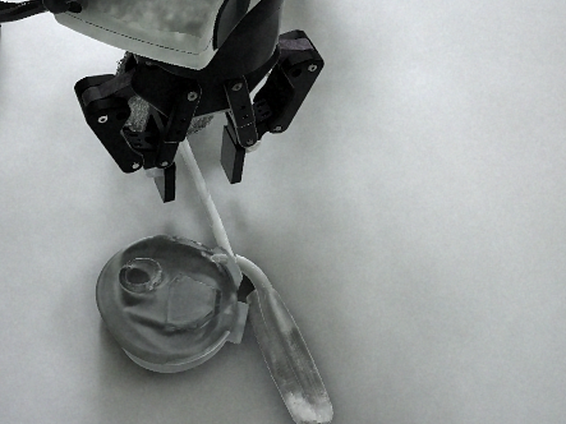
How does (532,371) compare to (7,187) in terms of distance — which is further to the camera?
(7,187)

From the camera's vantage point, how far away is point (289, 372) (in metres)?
0.398

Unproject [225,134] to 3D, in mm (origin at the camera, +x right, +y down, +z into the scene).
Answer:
(-36, -49, 450)

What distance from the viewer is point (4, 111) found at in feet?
1.671

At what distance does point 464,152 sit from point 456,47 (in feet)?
0.369

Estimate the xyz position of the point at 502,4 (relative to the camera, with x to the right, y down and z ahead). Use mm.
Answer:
(190, -180, 639)

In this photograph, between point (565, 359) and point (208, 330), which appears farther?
point (565, 359)

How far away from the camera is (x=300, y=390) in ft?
1.290

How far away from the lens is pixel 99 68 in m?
0.544

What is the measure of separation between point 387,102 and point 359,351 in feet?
0.689

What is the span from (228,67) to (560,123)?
1.072 feet

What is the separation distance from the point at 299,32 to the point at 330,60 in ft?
0.556

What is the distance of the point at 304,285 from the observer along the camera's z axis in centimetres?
45.6

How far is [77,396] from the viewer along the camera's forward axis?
15.62 inches

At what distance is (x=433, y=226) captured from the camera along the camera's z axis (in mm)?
493

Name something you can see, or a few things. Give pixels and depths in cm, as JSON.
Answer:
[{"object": "grey flask lid", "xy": [153, 325], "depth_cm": 41.3}, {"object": "grey brush", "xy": [286, 363], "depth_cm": 40.1}]

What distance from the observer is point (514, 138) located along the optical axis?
0.549m

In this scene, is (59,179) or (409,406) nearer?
(409,406)
